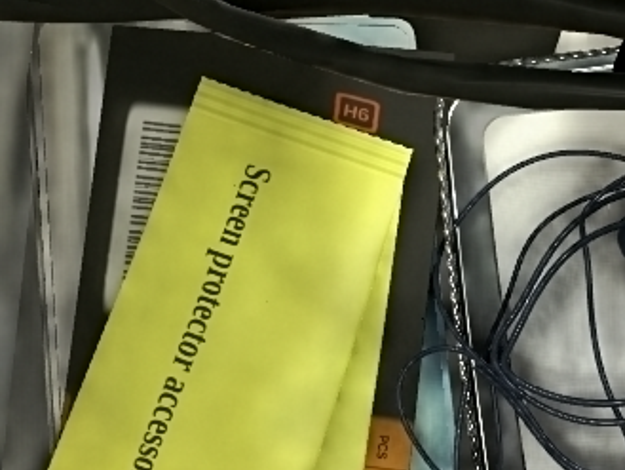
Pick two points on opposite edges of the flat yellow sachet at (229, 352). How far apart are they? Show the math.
Real size ≈ 6.1 cm
Edges: (110, 313), (339, 388)
Size in pixels = sqrt((339 - 110)^2 + (388 - 313)^2) = 241 px
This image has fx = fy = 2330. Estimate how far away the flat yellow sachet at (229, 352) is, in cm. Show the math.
Depth = focal length * real size / size in pixels = 2330 * 6.1 / 241 = 59.0 cm
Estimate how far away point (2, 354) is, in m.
0.60
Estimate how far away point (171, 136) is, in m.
0.60
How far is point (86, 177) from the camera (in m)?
0.61
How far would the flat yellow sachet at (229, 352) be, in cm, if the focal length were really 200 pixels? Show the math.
Depth = focal length * real size / size in pixels = 200 * 6.1 / 241 = 5.1 cm
